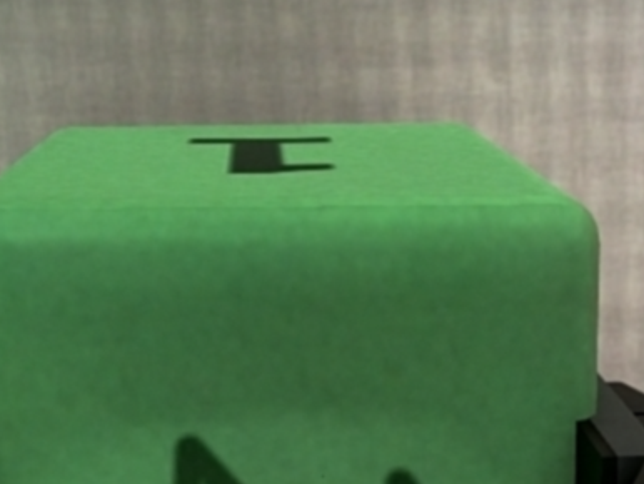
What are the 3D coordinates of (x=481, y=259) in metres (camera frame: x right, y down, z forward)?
(0.017, 0.002, 0.122)

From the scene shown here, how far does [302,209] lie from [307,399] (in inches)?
0.83

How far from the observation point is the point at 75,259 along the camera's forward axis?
0.392 feet

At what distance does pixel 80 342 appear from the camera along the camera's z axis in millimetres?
122

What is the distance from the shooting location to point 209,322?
0.122 meters

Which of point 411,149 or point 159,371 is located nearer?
point 159,371

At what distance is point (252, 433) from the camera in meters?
0.125

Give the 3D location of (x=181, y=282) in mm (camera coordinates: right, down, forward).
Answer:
(-15, 4, 121)

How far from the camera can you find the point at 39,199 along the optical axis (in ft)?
0.401

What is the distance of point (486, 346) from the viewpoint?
0.124 m

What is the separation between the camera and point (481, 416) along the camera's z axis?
0.414ft

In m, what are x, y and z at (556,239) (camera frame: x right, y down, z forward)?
(0.025, 0.000, 0.122)

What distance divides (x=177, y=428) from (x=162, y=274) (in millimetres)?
18

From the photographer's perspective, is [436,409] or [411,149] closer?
[436,409]

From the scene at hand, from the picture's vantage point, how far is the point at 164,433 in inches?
4.90

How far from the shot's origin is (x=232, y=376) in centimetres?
12.3

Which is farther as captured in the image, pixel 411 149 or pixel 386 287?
pixel 411 149

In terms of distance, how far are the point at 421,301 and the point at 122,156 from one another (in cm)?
5.1

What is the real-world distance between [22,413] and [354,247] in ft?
0.134

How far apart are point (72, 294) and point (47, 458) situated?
0.019 meters
